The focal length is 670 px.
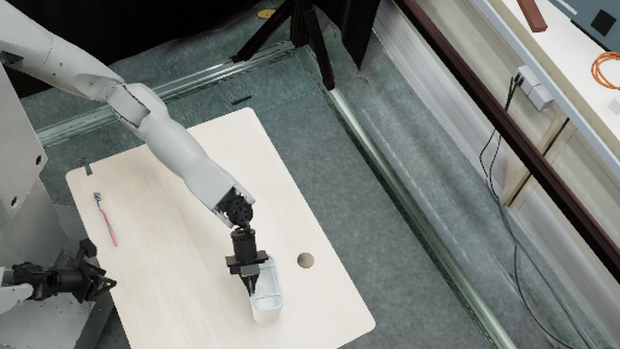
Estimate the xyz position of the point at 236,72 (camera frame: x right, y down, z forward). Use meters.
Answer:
(-0.322, -0.446, 2.922)

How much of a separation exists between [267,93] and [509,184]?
1.091m

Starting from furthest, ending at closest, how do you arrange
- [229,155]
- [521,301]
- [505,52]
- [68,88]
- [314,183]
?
1. [314,183]
2. [521,301]
3. [505,52]
4. [229,155]
5. [68,88]

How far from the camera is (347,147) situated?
280.0cm

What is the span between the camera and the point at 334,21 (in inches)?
122.88

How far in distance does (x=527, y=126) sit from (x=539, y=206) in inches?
12.04

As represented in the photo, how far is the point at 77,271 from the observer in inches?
61.48

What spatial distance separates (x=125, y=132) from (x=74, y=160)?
235 millimetres

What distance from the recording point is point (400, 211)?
264.6cm

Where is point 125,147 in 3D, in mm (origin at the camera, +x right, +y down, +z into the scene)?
(-753, -111, 2721)

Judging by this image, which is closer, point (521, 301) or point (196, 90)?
point (521, 301)

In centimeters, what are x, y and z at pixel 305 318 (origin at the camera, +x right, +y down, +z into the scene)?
(-1.3, 37.7, 174.7)

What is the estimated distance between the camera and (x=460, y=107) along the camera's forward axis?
8.802ft

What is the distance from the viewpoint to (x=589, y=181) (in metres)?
2.126

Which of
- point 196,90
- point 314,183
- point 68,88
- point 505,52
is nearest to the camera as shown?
point 68,88

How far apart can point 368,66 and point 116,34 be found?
1114 mm

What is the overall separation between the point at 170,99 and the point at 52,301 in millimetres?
1046

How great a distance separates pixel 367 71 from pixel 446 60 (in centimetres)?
88.4

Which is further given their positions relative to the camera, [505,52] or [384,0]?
[384,0]

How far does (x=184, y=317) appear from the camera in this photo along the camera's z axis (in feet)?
5.659

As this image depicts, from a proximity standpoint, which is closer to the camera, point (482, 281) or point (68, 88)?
point (68, 88)

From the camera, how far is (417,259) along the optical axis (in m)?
2.555

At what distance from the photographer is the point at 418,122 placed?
114.00 inches
